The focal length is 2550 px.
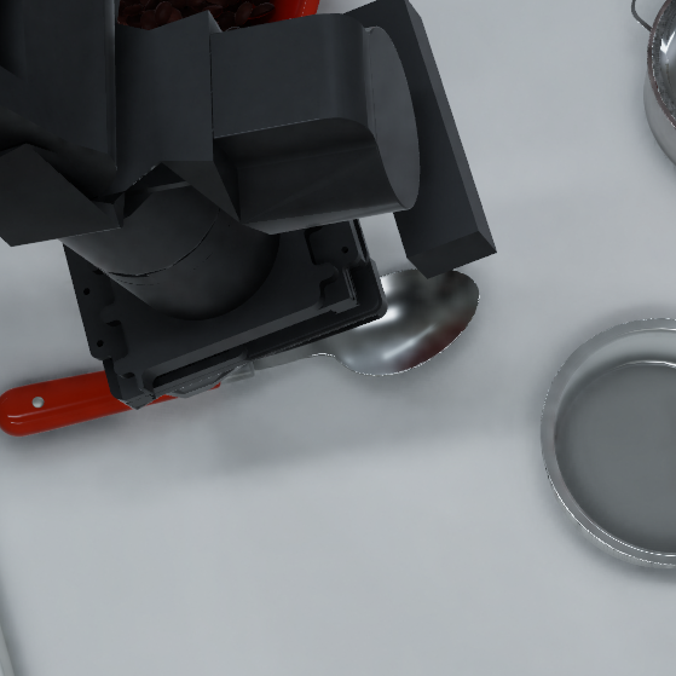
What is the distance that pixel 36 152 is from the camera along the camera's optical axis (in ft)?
2.343

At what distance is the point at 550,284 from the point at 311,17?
306 millimetres

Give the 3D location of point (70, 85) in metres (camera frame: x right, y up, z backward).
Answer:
(-0.075, 0.071, -0.719)

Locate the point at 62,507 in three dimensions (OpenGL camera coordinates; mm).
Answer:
(-105, -65, -984)

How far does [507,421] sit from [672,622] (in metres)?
0.102

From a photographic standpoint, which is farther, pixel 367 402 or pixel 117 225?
pixel 367 402

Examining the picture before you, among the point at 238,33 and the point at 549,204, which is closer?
the point at 238,33

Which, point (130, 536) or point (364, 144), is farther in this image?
point (130, 536)

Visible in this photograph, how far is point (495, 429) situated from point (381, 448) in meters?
0.046

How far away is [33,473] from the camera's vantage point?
3.240ft

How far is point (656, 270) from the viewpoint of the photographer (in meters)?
1.040

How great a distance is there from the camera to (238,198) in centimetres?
77.3

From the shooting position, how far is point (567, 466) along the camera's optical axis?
100.4 cm

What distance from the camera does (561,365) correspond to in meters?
0.991

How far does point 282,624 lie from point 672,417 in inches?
6.98

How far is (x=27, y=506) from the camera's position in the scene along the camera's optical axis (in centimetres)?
98.3

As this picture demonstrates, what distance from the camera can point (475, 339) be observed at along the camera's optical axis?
1022mm

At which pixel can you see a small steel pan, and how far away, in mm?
(623,438), 1010 mm
